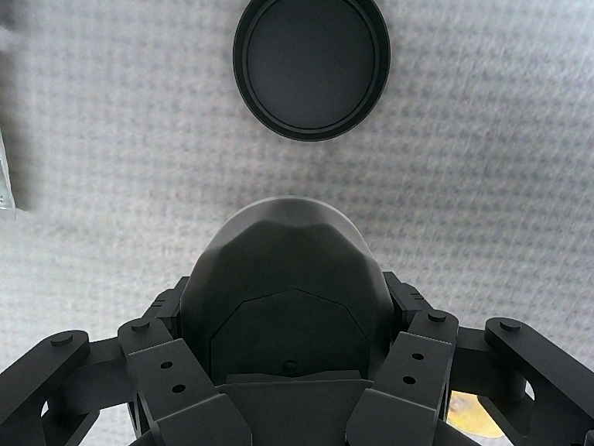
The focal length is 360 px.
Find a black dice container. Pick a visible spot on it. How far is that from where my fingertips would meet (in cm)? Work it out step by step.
Where the fingertips would meet: pixel (288, 295), depth: about 15.1 cm
Black dice container: pixel (307, 53), depth: about 20.2 cm
Forward = object depth - fingertip depth = 20.2 - 15.1 = 5.1 cm
Right of the fingertips: about 0.9 cm
Down from the fingertips: about -12.5 cm
Straight-line distance = sqrt(forward^2 + right^2 + down^2) = sqrt(5.1^2 + 0.9^2 + (-12.5)^2) = 13.5 cm
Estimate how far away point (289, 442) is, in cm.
6.5
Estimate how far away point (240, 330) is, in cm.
9.9
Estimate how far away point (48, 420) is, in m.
0.095
